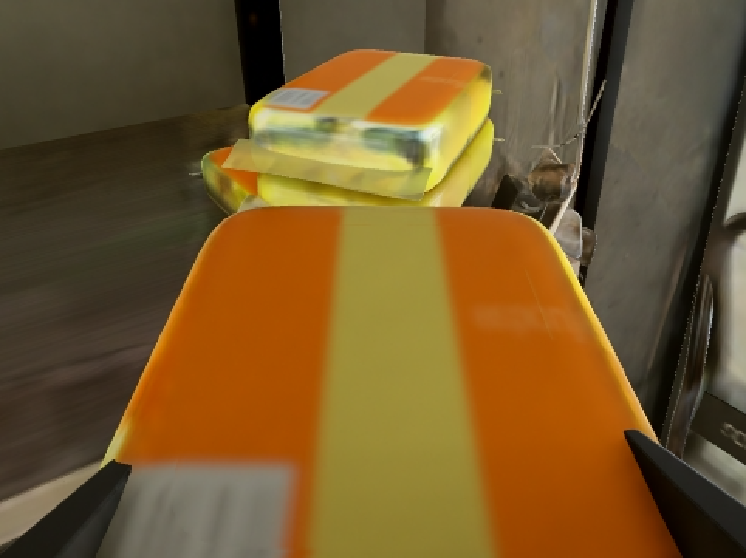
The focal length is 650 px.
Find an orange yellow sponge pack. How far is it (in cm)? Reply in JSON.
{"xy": [414, 132], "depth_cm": 23.3}
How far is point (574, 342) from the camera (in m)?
0.12
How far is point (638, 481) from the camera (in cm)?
8.9
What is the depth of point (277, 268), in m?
0.14
